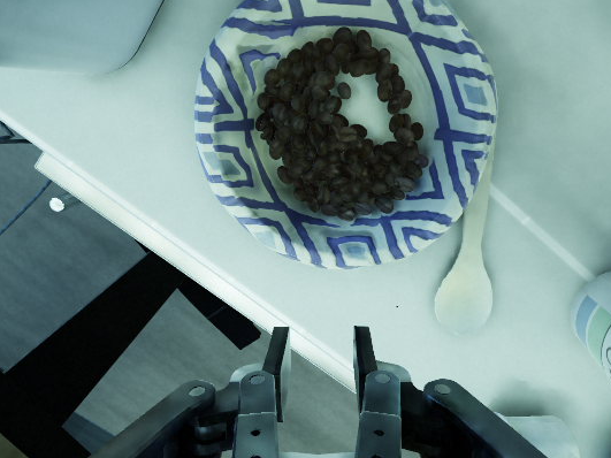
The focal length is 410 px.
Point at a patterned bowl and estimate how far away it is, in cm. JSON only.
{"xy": [262, 203], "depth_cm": 22.9}
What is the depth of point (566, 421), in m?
0.302
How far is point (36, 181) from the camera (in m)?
1.127
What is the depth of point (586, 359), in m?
0.286
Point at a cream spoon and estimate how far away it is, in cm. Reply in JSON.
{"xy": [452, 305], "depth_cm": 27.2}
